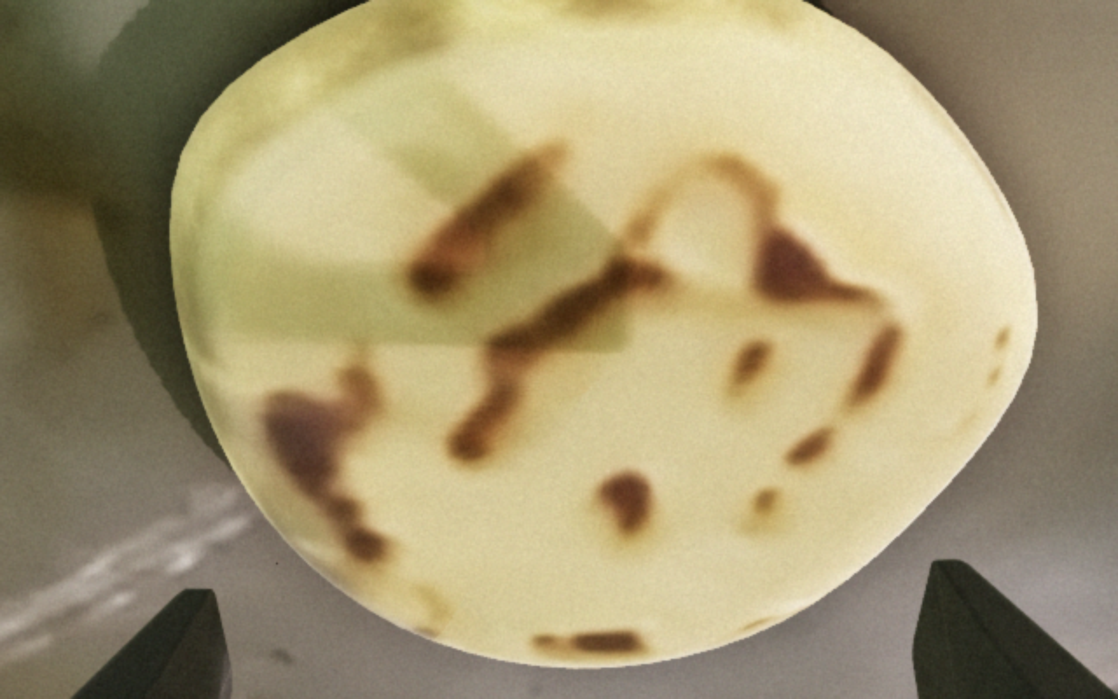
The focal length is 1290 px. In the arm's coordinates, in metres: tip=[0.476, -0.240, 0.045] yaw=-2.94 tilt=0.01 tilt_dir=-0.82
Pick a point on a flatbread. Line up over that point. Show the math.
Flatbread: pixel (531, 215)
Where the gripper would land: (571, 407)
Gap right in the image ≈ -0.005 m
Gap up in the image ≈ 0.027 m
Image right, in the arm's axes = (cos(yaw), sin(yaw)) = (cos(-2.94), sin(-2.94)) = (-0.980, -0.200)
Image up, in the arm's axes = (-sin(yaw), cos(yaw)) = (0.200, -0.980)
Move = gap right * image right + gap up * image up = -0.005 * (-0.980, -0.200) + 0.027 * (0.200, -0.980) = (0.010, -0.025) m
Target = tip + move = (0.476, -0.240) + (0.010, -0.025) = (0.486, -0.265) m
Distance to move = sqrt(0.010^2 + (-0.025)^2) = 0.027 m
Lined up before moving (within 0.02 m)? 0.027 >= 0.02, so no
